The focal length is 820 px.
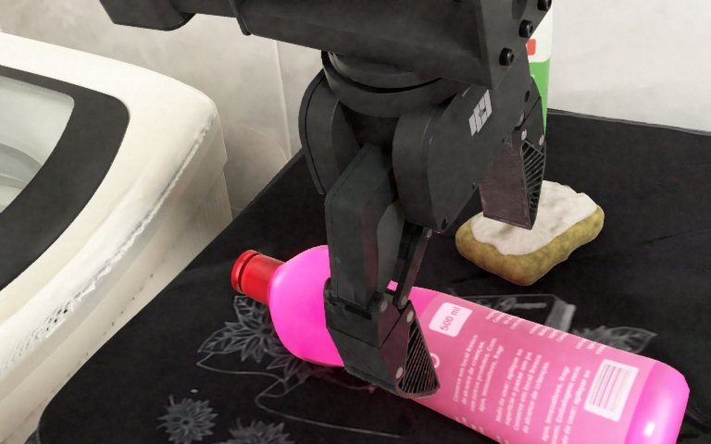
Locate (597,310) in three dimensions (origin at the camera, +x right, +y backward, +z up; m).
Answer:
(0.151, -0.513, -0.055)

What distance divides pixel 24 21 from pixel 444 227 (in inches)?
36.93

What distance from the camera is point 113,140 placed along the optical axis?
2.667 ft

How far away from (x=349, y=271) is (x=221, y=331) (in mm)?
255

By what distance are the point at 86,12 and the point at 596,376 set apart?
2.727 ft

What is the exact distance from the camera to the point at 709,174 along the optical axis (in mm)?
621

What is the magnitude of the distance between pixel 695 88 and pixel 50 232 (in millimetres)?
583

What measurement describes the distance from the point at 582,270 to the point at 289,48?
0.480 meters

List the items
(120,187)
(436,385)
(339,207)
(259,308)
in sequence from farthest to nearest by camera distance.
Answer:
1. (120,187)
2. (259,308)
3. (436,385)
4. (339,207)

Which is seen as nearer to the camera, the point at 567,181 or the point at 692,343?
the point at 692,343

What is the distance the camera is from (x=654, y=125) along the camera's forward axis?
0.684m

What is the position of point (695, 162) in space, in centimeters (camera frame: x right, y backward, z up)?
(26.2, -63.5, 4.6)

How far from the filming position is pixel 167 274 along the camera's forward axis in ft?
2.670

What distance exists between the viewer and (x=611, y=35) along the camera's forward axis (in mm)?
743

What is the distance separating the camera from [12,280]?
0.669 metres

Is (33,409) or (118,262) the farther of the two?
(118,262)

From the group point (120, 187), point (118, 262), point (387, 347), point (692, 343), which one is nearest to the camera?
point (387, 347)

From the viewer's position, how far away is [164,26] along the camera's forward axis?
304 millimetres

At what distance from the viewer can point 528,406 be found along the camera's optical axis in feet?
1.285

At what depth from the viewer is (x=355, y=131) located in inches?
11.48

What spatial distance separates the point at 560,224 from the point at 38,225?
0.444 m

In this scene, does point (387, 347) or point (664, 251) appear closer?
point (387, 347)

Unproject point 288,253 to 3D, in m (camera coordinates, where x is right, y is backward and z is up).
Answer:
(-0.048, -0.587, -0.023)
